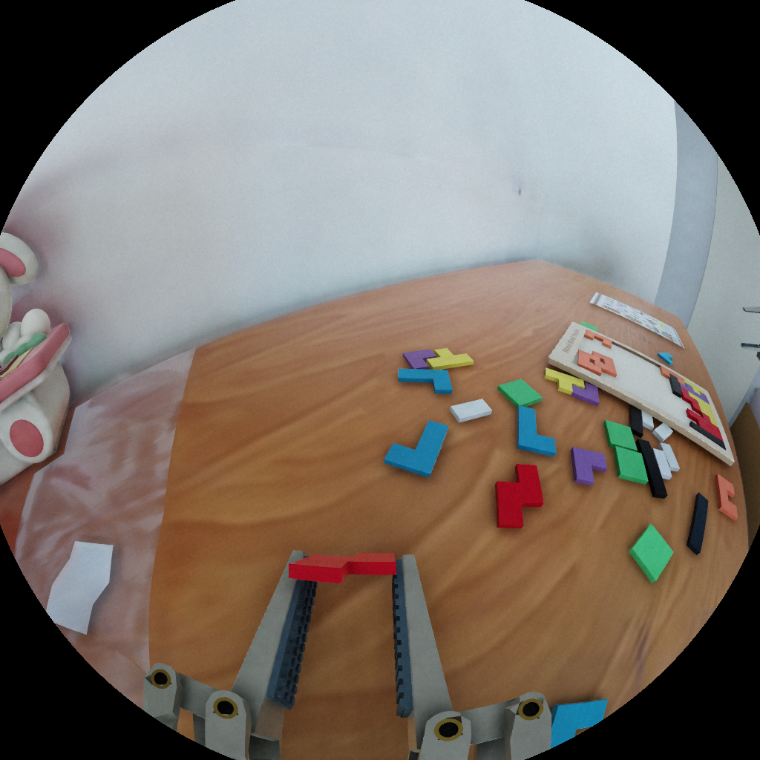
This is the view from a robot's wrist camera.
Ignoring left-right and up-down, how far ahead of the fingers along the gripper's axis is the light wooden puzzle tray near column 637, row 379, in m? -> 0.162 m
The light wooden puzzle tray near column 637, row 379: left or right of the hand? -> Right
